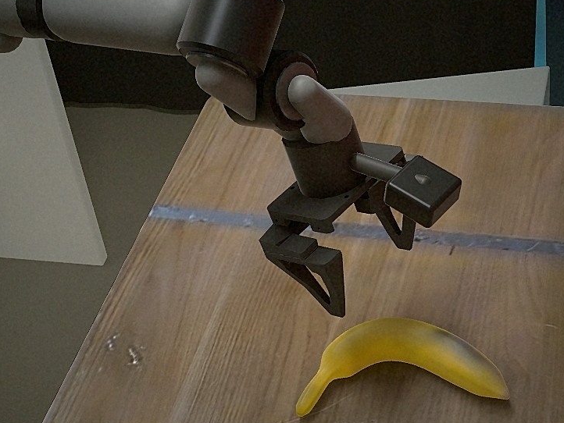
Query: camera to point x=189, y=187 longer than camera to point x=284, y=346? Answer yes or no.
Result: Yes
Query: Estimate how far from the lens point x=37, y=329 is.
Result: 2.44 metres
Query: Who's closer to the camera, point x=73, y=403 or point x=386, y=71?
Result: Point x=73, y=403
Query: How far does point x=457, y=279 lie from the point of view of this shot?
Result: 1.16 metres
